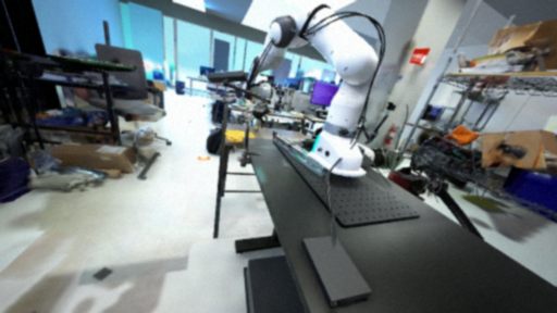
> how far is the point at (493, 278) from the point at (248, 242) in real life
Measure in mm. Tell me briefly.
Around 1048 millimeters.
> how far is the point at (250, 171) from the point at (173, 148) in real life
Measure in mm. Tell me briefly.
Around 1122 millimeters.
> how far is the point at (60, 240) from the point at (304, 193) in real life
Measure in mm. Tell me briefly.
Around 1459 millimeters.
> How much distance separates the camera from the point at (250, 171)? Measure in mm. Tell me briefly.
About 2166 millimeters from the camera.
